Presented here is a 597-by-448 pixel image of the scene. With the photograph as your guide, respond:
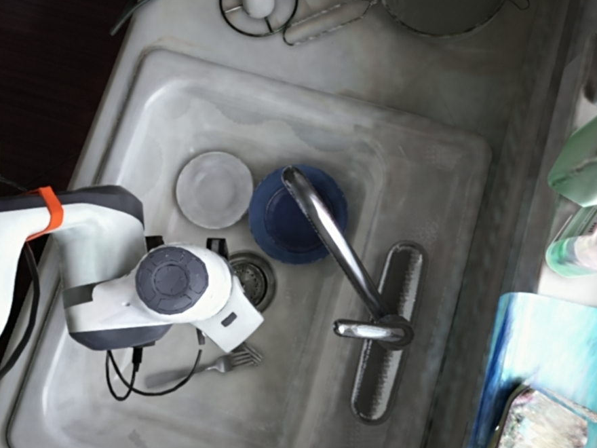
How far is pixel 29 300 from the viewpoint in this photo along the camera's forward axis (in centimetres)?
91.4

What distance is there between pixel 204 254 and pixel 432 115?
1.489 ft

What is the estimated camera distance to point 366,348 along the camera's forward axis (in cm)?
86.6

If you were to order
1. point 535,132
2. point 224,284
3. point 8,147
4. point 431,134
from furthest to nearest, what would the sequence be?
point 8,147 > point 431,134 > point 535,132 > point 224,284

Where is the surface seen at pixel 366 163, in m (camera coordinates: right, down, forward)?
(0.109, -0.097, 0.992)

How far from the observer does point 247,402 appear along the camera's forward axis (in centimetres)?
106.3

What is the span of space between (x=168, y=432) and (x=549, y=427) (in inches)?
24.50

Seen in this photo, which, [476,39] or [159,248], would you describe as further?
[476,39]

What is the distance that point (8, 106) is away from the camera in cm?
189.7

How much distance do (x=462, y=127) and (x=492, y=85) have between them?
82mm

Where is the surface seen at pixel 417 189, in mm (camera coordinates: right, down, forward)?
(174, -51, 904)

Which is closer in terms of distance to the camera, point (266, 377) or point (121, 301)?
point (121, 301)

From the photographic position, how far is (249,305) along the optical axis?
0.75 m

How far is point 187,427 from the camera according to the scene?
1.03m

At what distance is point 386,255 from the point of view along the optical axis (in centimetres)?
89.2

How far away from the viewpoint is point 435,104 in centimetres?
92.6

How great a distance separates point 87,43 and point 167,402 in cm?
130.5
